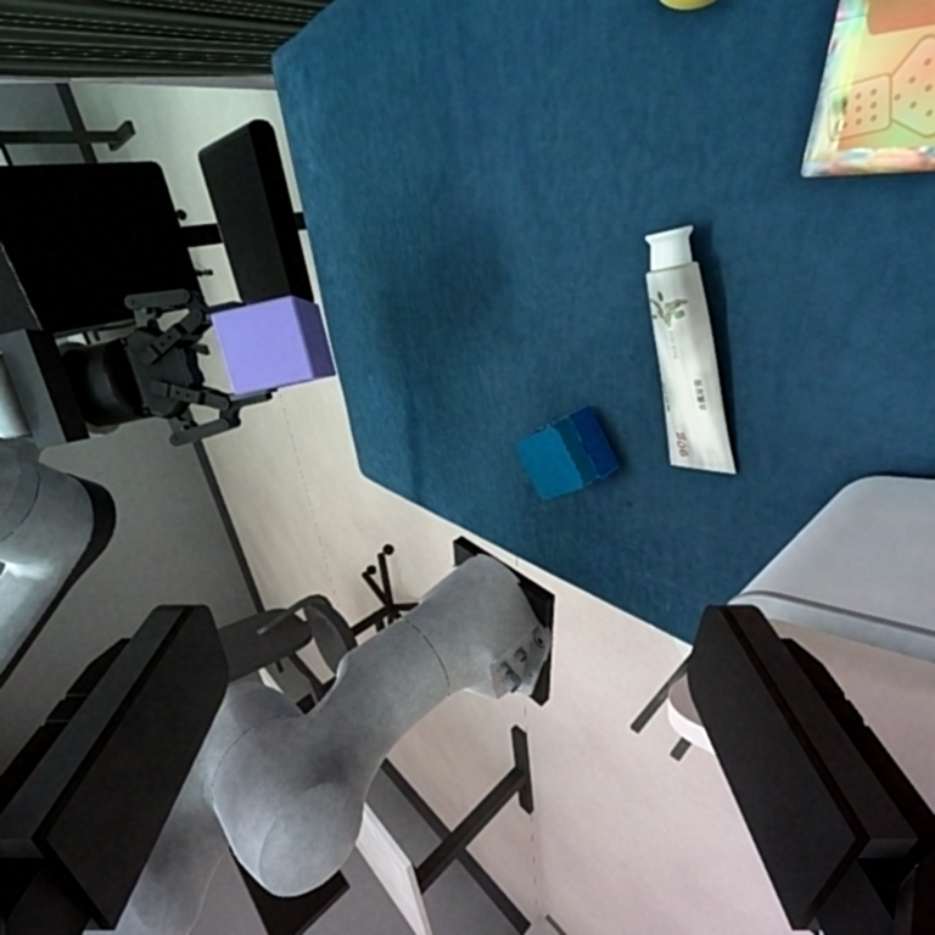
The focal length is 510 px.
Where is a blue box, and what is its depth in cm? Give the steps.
Position in the image: (583, 455)
Edges: (528, 475), (604, 436)
Size in the image = sqrt((604 - 528)^2 + (475 - 436)^2) = 85 px
Physical size: about 8.0 cm
Depth = focal length * physical size / size in the image = 510 * 8.0 / 85 = 48.0 cm
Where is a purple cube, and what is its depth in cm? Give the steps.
Position in the image: (257, 340)
Edges: (222, 356), (326, 332)
Size in the image = sqrt((326 - 222)^2 + (356 - 332)^2) = 107 px
Physical size: about 9.5 cm
Depth = focal length * physical size / size in the image = 510 * 9.5 / 107 = 45.3 cm
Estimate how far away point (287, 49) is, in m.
0.61
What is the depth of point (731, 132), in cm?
31.8
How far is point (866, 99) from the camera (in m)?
0.24
